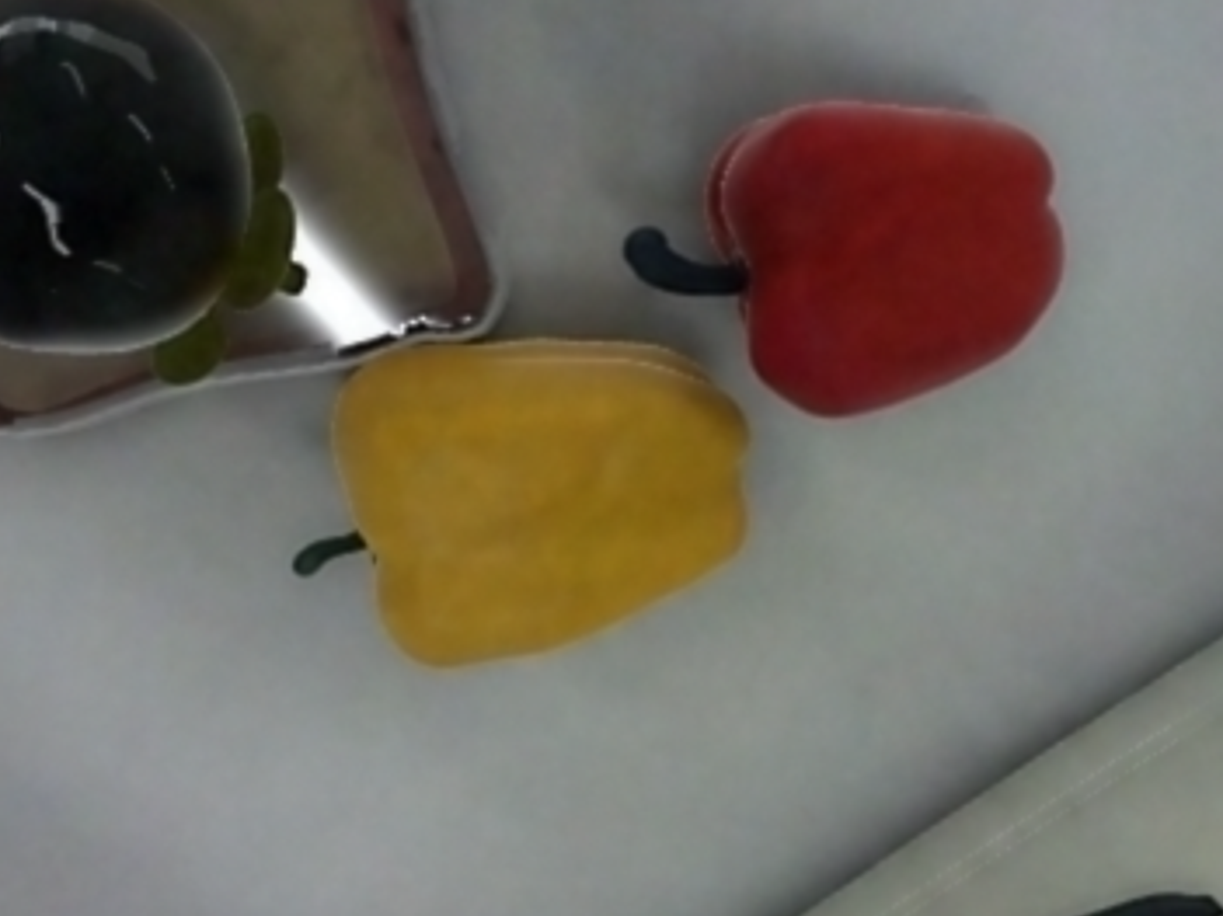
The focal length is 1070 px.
Measured across, the yellow bell pepper at (x=576, y=437) comes to 3.4 in.
The physical width of the red bell pepper at (x=897, y=217) comes out to 2.8 in.
The image puts the glossy black round fruit at (x=109, y=231) at a depth of 6.8 in.
From the look of it, the red bell pepper at (x=897, y=217) is 7.9 in from the camera.
